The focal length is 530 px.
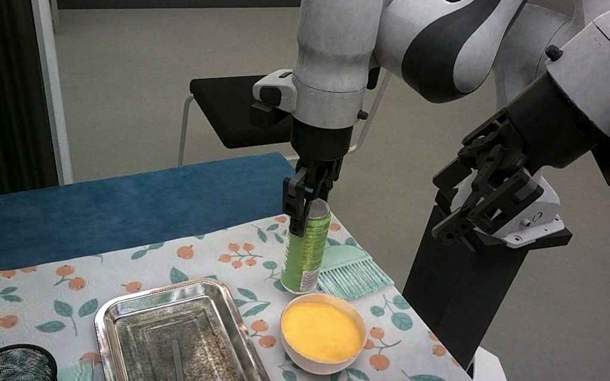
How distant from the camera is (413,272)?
1167 millimetres

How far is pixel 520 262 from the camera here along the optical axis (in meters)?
1.039

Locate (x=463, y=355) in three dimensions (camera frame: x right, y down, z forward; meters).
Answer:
(0.360, 0.373, 1.194)

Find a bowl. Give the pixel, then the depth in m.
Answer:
[326, 330], 0.720 m

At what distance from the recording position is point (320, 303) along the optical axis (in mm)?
753

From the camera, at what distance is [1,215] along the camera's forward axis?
2.831 feet

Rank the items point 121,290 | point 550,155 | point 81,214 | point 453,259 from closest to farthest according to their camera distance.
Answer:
point 550,155
point 121,290
point 81,214
point 453,259

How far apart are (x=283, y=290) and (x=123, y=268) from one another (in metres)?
0.246

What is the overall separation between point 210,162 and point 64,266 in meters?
0.380

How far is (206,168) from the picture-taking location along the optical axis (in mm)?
1058

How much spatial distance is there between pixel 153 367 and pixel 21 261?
0.285 m

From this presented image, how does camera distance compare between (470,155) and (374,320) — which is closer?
(470,155)

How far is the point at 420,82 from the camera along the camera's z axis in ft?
1.799

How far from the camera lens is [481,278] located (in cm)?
102.8

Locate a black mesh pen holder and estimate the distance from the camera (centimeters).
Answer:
(53, 373), 54.0 centimeters

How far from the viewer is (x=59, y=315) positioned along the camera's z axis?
0.719m

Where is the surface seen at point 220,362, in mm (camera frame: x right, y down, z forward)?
(-111, 226, 693)

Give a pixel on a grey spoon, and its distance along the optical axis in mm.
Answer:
(177, 359), 683 mm

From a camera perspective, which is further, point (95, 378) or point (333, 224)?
point (333, 224)

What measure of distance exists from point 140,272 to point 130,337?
0.121 m
